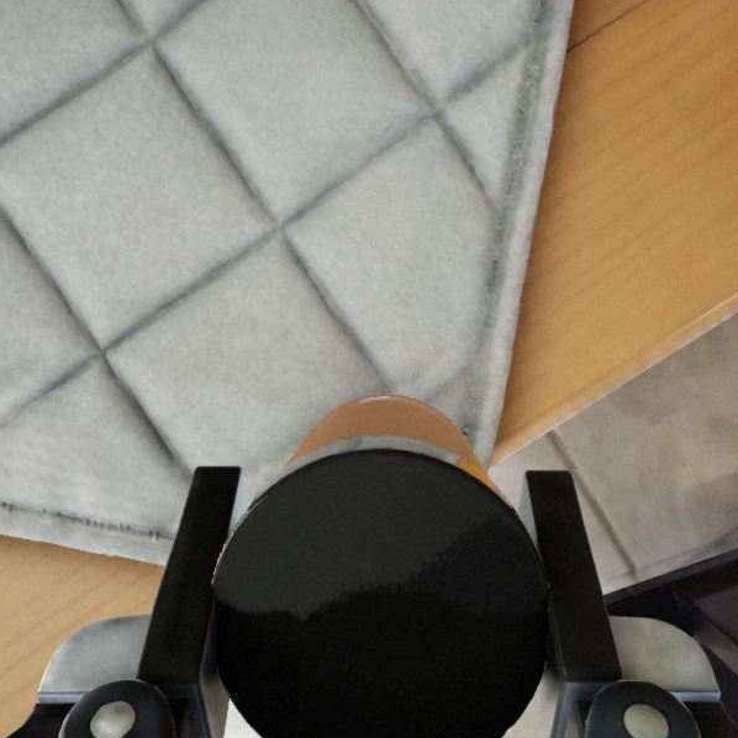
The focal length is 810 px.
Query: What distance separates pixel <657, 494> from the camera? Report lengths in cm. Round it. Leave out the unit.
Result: 111
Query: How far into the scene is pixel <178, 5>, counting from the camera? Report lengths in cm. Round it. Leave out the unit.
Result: 21
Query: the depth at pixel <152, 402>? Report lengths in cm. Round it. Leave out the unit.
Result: 21
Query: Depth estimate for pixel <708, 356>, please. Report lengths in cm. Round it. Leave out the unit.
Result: 110
